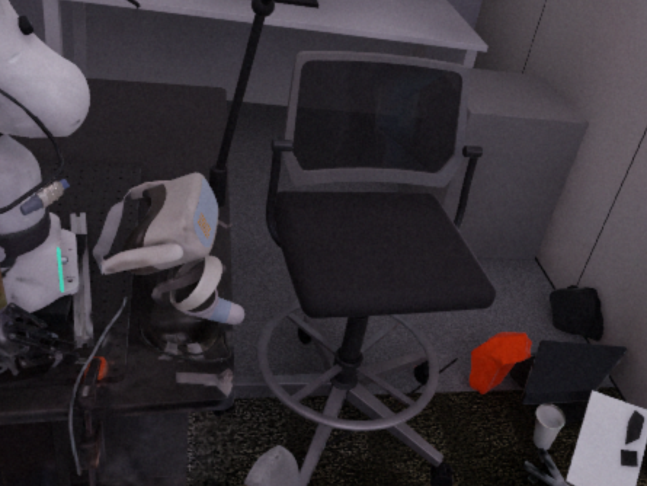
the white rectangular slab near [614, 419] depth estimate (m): 2.0
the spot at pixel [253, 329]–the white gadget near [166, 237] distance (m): 1.4
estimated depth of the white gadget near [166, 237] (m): 1.0
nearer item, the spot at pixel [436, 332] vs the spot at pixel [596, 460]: spot at pixel [596, 460]
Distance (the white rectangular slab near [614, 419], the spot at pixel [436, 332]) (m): 0.7
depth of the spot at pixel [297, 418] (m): 2.1
